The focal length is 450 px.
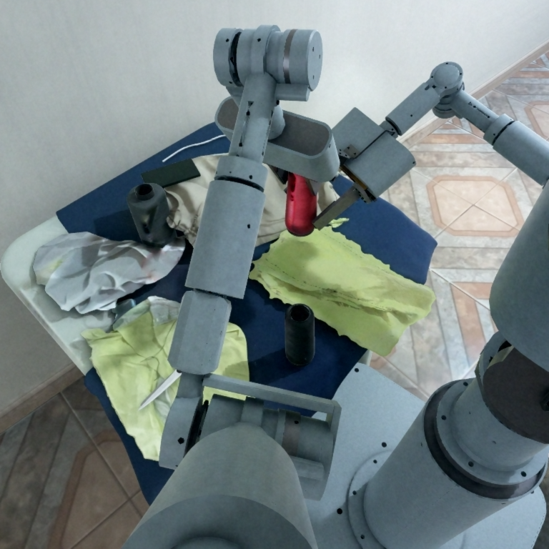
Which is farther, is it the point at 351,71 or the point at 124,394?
the point at 351,71

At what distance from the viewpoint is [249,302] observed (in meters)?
0.879

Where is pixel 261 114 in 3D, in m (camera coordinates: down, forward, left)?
(-0.143, 0.404, 0.011)

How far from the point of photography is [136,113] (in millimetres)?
1144

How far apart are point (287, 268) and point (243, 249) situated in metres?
0.523

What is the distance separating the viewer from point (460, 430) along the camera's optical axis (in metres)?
0.559

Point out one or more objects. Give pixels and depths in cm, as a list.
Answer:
- grey white cloth (91, 269): 89.4 cm
- dark green flat block (164, 179): 95.1 cm
- black handled scissors (152, 396): 74.1 cm
- black thread cone (305, 332): 72.1 cm

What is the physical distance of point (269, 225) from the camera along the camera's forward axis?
3.164ft

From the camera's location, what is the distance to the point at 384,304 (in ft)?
2.783

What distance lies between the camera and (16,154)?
0.997 meters

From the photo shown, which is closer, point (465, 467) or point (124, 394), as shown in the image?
point (465, 467)

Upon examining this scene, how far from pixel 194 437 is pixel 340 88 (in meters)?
1.572

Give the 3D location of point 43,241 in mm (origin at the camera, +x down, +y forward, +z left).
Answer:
(-73, 988, 504)

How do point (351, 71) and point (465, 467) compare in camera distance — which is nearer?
point (465, 467)

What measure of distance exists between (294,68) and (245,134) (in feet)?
0.234

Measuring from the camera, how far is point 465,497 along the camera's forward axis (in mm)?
577

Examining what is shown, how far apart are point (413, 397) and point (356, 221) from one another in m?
0.491

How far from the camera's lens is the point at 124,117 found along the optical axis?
3.694 feet
